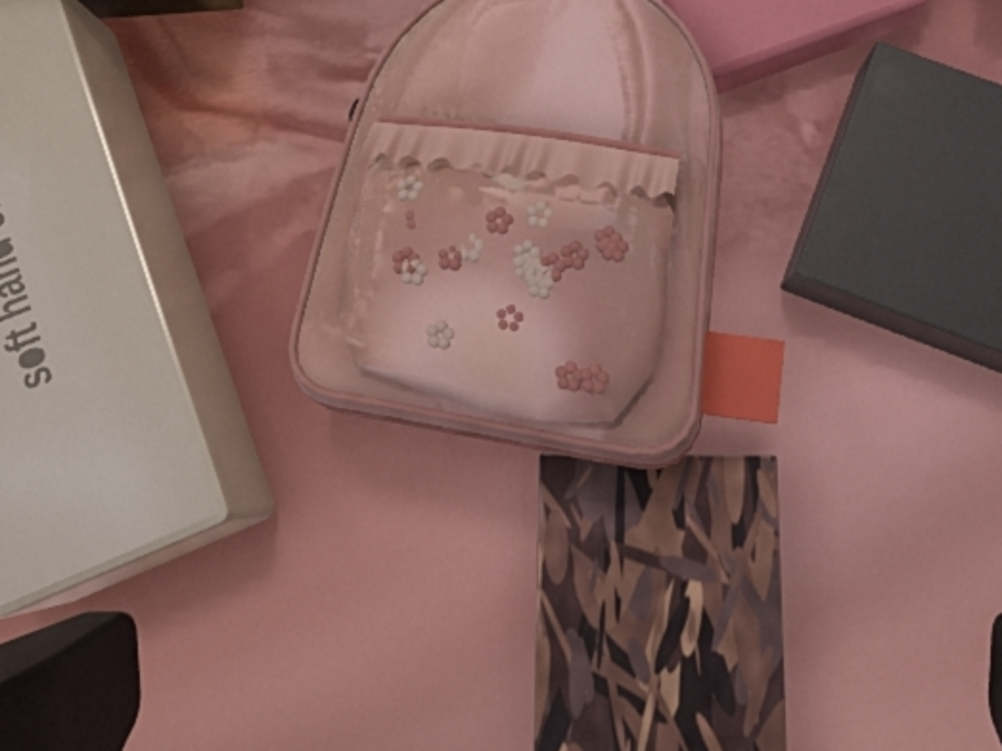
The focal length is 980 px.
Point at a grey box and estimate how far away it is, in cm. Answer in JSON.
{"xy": [943, 211], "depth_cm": 23.7}
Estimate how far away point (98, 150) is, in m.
0.230
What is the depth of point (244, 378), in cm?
25.0
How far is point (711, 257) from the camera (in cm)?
22.0
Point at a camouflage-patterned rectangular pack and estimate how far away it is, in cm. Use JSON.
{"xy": [654, 581], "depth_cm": 21.9}
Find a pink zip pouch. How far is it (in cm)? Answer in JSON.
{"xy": [556, 144], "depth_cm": 20.9}
